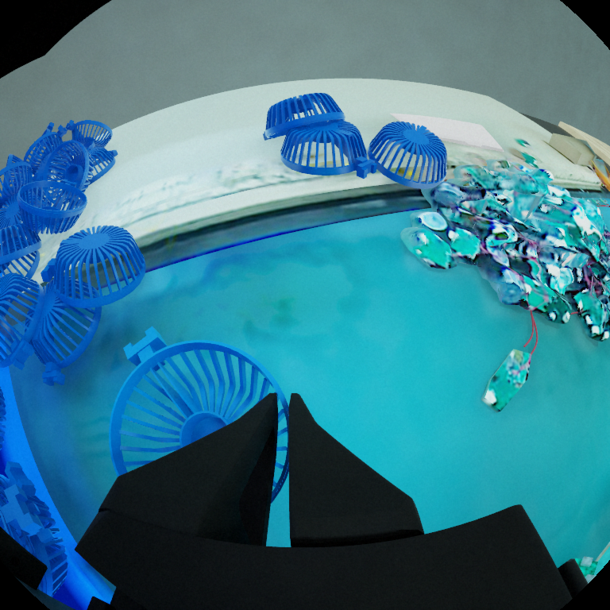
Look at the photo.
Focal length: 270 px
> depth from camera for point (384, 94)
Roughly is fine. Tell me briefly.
Approximately 42 centimeters.
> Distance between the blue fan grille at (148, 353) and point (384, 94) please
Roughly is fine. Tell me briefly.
~58 centimeters
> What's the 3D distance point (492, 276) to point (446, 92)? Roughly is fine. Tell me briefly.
Roughly 68 centimeters in a straight line.
